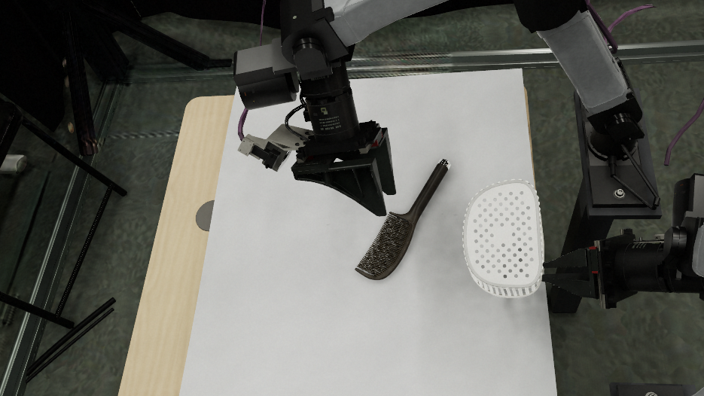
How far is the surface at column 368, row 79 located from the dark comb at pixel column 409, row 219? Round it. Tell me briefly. I get 0.29 meters.
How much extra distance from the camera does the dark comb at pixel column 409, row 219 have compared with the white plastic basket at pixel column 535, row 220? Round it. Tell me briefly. It's 0.23 meters farther away.
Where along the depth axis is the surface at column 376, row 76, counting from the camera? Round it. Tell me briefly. That's 1.94 meters.
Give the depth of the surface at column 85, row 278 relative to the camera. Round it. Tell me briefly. The surface at column 85, row 278 sits about 1.75 meters away.
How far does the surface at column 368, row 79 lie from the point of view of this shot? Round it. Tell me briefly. Somewhere near 1.12 meters.
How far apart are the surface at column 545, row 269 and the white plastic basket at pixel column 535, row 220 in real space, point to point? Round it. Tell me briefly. About 0.89 meters apart.
